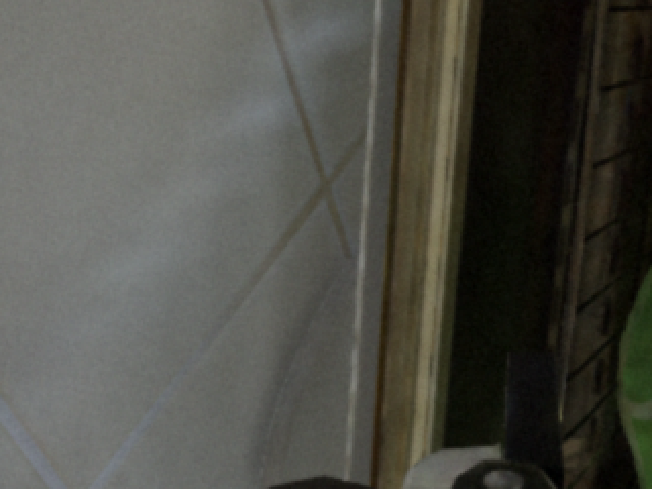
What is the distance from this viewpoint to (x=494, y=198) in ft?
1.039

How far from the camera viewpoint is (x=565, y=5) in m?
0.336

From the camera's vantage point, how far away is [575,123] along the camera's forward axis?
364mm

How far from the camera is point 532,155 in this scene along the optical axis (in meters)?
0.336

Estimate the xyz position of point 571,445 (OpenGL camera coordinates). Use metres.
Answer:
(0.088, -0.072, -0.397)

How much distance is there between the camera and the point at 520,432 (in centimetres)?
13.8

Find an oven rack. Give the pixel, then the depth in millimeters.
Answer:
(581,206), 280 millimeters

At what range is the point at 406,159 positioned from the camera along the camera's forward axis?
10.97 inches

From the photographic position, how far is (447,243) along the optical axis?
0.295m

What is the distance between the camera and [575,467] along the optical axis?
0.398 metres

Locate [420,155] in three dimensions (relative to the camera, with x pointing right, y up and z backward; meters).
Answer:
(0.024, 0.022, -0.283)
